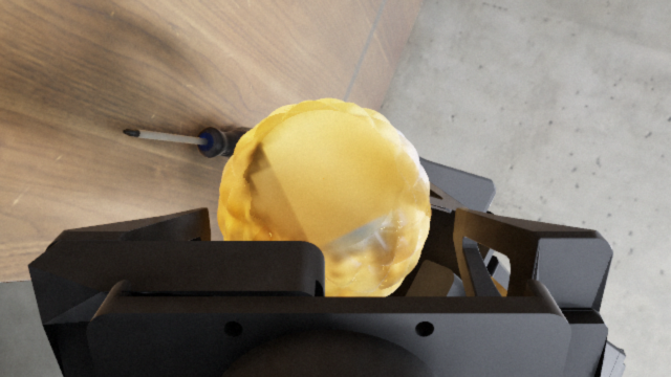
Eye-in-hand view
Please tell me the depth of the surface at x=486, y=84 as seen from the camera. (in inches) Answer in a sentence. The depth is 39.4 inches.
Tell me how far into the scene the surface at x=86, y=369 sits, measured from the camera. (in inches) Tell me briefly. Somewhere near 5.6 inches.
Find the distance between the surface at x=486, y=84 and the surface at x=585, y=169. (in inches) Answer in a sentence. The distance is about 9.3 inches.
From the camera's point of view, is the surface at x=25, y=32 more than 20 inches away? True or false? False.
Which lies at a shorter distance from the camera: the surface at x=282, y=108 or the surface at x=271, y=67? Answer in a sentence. The surface at x=282, y=108 sits closer.
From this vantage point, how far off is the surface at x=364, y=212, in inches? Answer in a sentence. The surface at x=364, y=212 sits about 6.9 inches away.
